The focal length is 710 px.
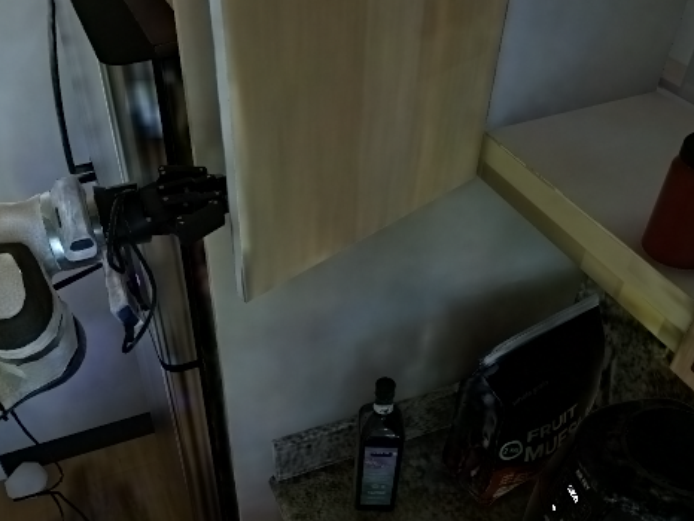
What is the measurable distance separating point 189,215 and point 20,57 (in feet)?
3.61

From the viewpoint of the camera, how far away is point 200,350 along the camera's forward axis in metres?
1.09

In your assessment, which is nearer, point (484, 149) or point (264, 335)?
point (484, 149)

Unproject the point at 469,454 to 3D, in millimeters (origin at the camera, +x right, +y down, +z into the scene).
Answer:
(213, 354, 1294)

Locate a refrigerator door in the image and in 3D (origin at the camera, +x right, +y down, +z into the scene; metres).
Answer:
[137,103], at (-0.246, -0.180, 0.807)

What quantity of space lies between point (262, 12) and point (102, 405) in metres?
1.96

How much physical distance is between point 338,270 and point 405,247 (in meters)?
0.11

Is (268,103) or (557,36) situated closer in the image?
(268,103)

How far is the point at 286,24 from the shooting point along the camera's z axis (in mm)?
670

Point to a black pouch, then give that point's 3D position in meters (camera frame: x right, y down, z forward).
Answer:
(502, 426), at (0.244, 0.274, 1.176)

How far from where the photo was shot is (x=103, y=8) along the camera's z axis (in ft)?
2.96

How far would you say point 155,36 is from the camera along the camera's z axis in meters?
0.84

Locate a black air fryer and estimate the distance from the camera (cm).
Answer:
(621,502), 94.8 cm

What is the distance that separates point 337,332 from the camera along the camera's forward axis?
114.8cm

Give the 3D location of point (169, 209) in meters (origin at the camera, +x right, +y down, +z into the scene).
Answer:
(-0.197, -0.055, 0.754)

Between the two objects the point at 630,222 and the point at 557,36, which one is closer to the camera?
the point at 630,222

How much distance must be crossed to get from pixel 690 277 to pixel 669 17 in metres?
0.43

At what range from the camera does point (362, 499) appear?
1234 millimetres

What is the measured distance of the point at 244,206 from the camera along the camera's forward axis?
2.434ft

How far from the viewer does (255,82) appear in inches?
26.58
